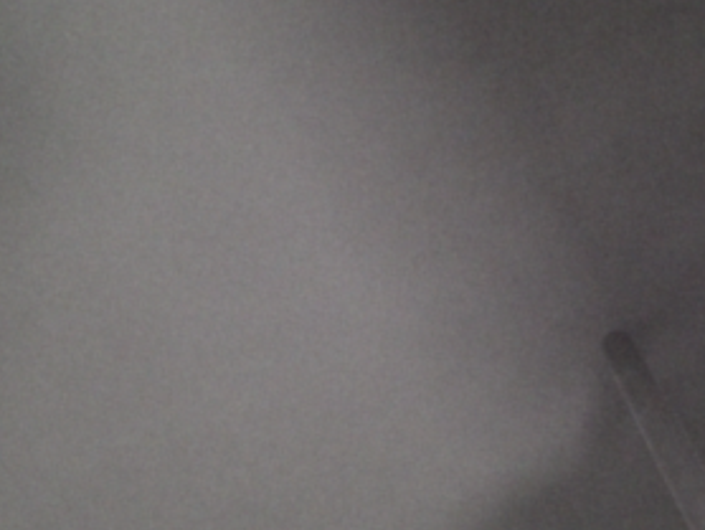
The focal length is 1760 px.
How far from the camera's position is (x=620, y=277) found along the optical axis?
1.02m

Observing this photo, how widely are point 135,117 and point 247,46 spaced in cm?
7.3

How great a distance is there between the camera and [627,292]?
3.361 ft

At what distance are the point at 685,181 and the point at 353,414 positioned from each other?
0.23 metres

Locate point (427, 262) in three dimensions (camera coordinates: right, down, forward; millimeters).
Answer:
(42, -2, 1008)

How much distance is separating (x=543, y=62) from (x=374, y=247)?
0.462ft

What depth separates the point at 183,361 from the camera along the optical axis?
1.02 m

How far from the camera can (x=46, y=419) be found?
1027 mm

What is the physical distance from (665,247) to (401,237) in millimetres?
150

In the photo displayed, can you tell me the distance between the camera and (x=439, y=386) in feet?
3.40

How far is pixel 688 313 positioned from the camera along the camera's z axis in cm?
103.2

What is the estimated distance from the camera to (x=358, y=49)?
95.8cm

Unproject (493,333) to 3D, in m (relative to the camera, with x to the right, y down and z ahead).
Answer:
(0.081, 0.039, 1.028)

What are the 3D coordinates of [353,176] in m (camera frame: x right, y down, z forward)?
(0.001, -0.050, 0.985)

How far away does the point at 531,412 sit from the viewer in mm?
1048

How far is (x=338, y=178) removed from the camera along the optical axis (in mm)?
985

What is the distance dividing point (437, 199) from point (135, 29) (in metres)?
0.19
